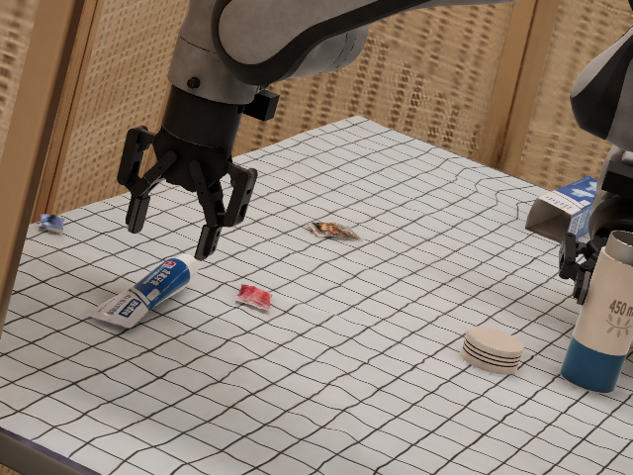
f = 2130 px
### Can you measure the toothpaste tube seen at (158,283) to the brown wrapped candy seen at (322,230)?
In the real scene, the toothpaste tube seen at (158,283) and the brown wrapped candy seen at (322,230) are separated by 42 cm, point to point.

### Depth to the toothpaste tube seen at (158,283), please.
The toothpaste tube seen at (158,283) has a depth from the camera of 214 cm.

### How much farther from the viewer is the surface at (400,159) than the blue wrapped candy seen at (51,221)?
The offset in depth of the surface at (400,159) relative to the blue wrapped candy seen at (51,221) is 66 cm.

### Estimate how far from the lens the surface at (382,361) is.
The surface at (382,361) is at a depth of 218 cm.

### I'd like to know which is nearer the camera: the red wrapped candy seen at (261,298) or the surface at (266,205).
Between the red wrapped candy seen at (261,298) and the surface at (266,205), the one more in the foreground is the red wrapped candy seen at (261,298).

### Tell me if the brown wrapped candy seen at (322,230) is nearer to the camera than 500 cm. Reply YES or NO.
YES

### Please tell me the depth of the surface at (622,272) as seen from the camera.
Relative to the camera, the surface at (622,272) sits at a depth of 222 cm.

